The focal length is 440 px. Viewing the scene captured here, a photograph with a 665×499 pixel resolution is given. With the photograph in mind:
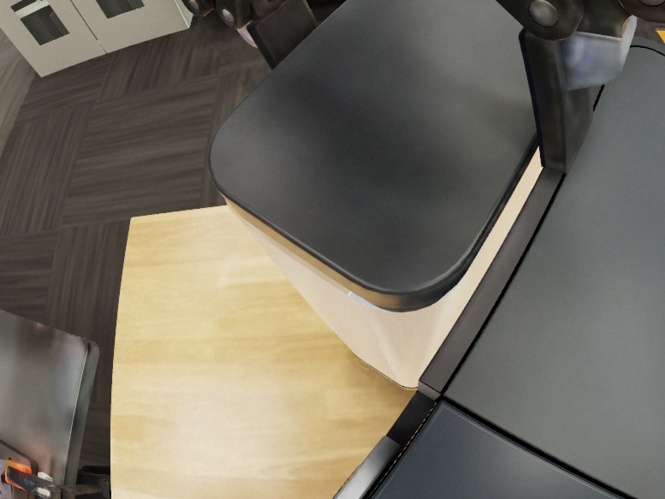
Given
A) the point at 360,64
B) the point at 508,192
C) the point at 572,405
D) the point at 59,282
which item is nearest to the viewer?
the point at 572,405

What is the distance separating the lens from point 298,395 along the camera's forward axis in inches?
15.31

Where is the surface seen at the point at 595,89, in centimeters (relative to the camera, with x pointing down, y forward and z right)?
(-4.3, 10.1, 7.2)

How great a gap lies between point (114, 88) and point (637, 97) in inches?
79.83

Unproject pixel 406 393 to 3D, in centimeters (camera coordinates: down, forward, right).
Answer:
(12.7, 37.3, 6.3)

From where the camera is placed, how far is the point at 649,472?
0.07m

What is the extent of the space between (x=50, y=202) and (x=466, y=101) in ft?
6.03

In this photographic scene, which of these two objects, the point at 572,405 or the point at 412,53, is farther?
the point at 412,53

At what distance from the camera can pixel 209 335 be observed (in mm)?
425

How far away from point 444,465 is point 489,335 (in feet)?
0.09

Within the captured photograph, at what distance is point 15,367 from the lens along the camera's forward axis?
1.435 feet

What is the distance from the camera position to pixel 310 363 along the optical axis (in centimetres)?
39.8

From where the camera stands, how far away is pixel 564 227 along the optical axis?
90 mm

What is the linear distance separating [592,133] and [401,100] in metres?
0.05

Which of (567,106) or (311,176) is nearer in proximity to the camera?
(567,106)

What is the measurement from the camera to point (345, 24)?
12.6 cm

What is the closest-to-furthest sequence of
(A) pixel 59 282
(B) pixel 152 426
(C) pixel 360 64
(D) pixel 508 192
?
(D) pixel 508 192, (C) pixel 360 64, (B) pixel 152 426, (A) pixel 59 282

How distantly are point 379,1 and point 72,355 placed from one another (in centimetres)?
47.6

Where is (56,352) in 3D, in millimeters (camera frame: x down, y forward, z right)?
(125, 436, -317)

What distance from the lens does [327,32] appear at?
0.13 meters

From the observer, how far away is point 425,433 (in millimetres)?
80

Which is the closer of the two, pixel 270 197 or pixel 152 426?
pixel 270 197

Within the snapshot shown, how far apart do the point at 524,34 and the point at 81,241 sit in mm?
1641
